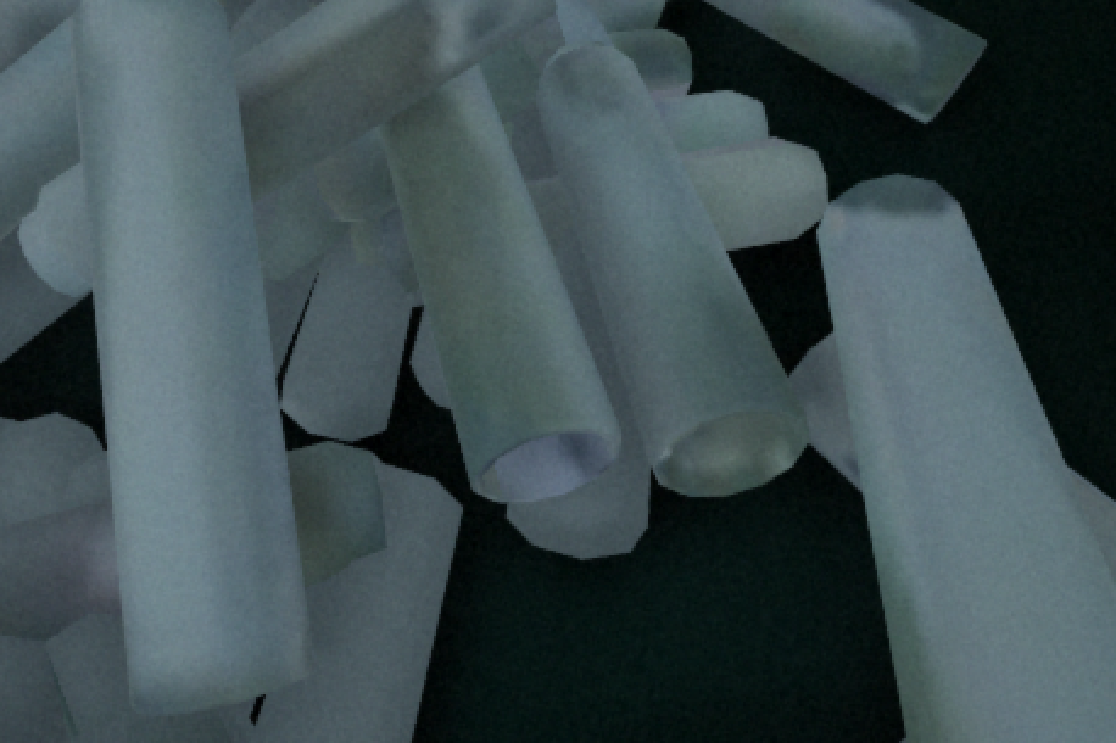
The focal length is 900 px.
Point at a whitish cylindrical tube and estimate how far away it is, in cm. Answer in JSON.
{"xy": [512, 298], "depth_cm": 10.6}
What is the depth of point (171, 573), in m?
0.09
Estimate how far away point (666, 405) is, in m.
0.10
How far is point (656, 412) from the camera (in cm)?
10.1
